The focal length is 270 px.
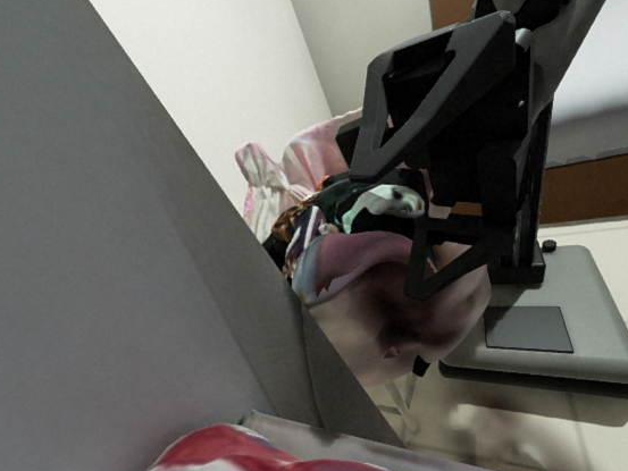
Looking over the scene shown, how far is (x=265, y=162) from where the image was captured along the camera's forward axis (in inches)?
32.33

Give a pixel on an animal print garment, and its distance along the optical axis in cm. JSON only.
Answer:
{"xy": [278, 227], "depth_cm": 70.3}

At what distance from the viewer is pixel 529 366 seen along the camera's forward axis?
66.5 centimetres

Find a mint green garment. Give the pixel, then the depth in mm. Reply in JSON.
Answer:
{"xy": [371, 199], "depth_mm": 546}

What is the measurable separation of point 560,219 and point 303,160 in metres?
1.19

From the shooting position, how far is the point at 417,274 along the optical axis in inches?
6.90

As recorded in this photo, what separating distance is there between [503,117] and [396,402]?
0.74 meters

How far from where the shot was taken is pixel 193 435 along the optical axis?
0.12m

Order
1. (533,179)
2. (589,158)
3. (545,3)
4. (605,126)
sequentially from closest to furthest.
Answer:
(545,3) → (533,179) → (605,126) → (589,158)

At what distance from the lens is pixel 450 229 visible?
0.19 m

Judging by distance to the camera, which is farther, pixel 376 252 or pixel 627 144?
pixel 627 144

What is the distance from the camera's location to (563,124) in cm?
97.0

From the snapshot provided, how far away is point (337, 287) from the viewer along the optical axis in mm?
204

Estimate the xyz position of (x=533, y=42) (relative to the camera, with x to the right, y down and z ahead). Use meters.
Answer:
(0.102, -0.087, 0.128)

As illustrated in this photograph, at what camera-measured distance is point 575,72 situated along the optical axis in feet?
3.48

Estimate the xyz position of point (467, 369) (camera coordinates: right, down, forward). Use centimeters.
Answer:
(49.0, 42.4, 78.1)

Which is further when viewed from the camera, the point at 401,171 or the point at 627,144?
the point at 627,144

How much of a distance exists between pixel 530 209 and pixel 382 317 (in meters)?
0.60

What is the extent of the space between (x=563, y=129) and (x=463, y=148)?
3.918 feet
